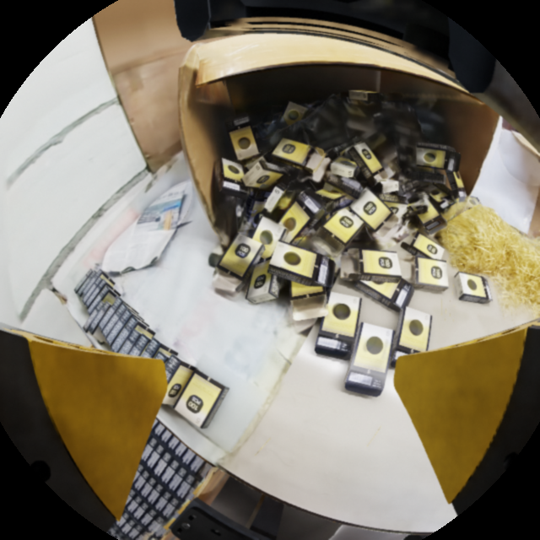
Distance from the empty small box at column 313, row 298 to the point at column 430, row 159 (centimeters)? No need to be exact. Digits only. Answer: 36
What's the z-distance of the empty small box at column 313, row 298 from the camera (centimeters)? No need to be exact. Digits only. Answer: 30
What's the depth to the point at column 387, row 356 (centimeters)? No need to be exact. Digits only. Answer: 23
Between the point at column 421, row 264 and the point at column 428, row 118, how much farther out is the latter (centimeters)? No need to be exact. Digits only. Answer: 5
Estimate depth: the point at column 298, row 149. Report lengths in centimeters. No need to be exact. Digits only. Answer: 34
From the camera, how far is the point at column 461, row 332 (centimeters)? No need to be exact. Digits only. Answer: 23
distance from camera to the point at column 430, row 159 (centimeters)? No need to be exact. Digits only. Answer: 30
